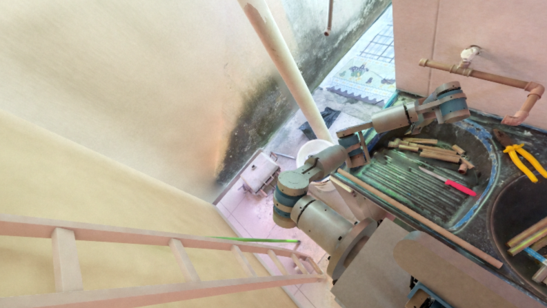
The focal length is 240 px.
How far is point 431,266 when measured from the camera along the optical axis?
0.942 ft

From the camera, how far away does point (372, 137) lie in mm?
1109

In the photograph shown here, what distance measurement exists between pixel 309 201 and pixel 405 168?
2.123 feet

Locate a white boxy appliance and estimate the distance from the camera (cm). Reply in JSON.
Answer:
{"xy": [254, 178], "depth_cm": 207.2}

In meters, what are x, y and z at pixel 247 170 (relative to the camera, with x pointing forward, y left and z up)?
(2.134, 0.236, -0.152)

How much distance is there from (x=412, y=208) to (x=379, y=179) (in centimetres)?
17.2

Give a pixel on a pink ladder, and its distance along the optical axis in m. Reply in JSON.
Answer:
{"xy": [46, 304], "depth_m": 0.432}

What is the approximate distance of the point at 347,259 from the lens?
524 millimetres

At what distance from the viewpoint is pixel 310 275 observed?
1.444m

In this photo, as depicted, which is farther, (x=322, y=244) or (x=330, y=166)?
(x=330, y=166)

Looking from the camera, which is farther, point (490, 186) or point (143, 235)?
point (490, 186)

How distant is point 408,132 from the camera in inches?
40.76

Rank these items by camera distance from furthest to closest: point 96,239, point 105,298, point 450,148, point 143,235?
point 450,148 > point 143,235 > point 96,239 > point 105,298

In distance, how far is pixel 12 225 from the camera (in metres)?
0.536

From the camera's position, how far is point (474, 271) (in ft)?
0.904

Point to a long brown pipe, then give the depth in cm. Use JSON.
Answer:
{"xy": [488, 257], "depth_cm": 75.4}

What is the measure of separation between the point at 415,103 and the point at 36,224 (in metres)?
1.203

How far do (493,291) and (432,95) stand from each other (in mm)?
658

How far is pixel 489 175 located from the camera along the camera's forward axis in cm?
90.8

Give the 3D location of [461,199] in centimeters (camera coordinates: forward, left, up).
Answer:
(93.5, -70.1, -17.6)
